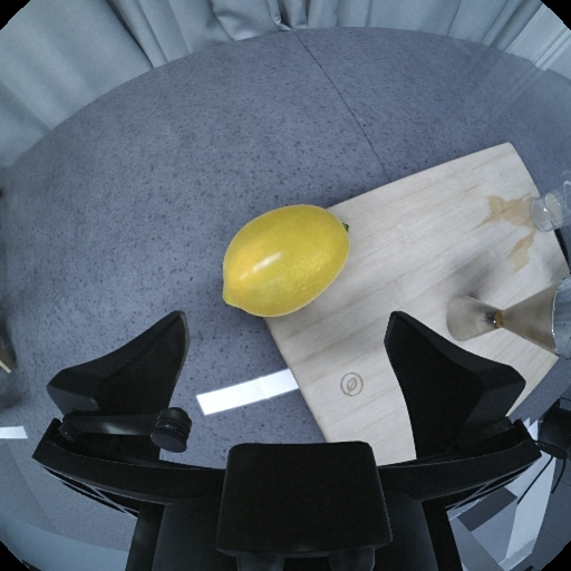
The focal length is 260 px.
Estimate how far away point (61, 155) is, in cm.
23.4
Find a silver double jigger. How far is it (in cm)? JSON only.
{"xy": [528, 317], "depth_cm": 10.8}
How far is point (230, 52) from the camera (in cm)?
24.8
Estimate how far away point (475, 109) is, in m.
0.243
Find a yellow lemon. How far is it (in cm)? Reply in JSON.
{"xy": [311, 241], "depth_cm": 14.2}
